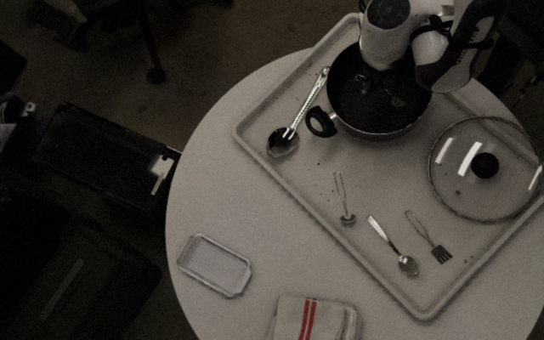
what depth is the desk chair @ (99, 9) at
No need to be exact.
1.8 m, roughly.
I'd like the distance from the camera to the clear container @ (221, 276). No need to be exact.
Its depth is about 1.3 m.
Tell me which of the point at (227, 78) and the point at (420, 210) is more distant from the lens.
The point at (227, 78) is the farther one.
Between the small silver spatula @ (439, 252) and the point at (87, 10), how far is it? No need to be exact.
Estimated: 1.3 m.
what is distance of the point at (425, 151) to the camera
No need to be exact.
About 1.3 m.
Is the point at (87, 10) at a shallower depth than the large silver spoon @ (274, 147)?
no
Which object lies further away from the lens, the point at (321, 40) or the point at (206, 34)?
the point at (206, 34)
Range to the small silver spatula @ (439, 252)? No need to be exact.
1.3 m from the camera.
